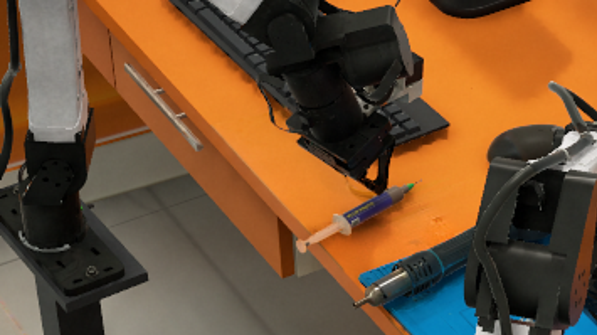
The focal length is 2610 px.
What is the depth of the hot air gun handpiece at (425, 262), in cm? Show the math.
True size ≈ 3.6 cm
Edges: (420, 251), (436, 282)
Size in pixels = √((436 − 420)² + (282 − 251)²) = 35 px
Depth = focal length × true size ÷ size in pixels = 2610 × 3.6 ÷ 35 = 268.5 cm
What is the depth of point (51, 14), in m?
2.557
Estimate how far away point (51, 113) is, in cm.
262.6
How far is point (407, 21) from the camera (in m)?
3.102
